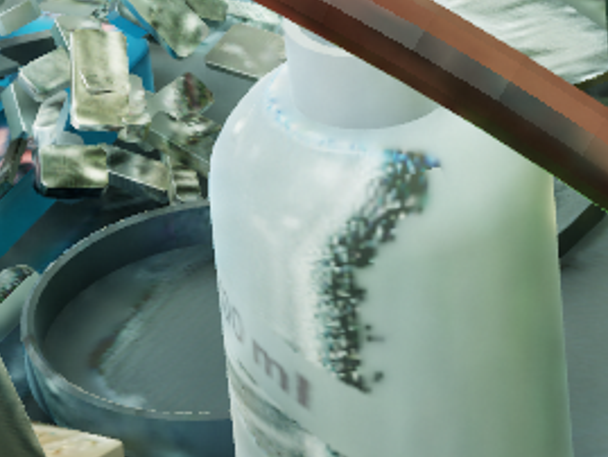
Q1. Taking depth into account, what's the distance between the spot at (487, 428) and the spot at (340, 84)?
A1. roughly 4.3 cm

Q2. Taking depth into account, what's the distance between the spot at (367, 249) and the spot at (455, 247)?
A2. roughly 1.0 cm

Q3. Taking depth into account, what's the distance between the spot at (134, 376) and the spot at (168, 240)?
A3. roughly 2.8 cm

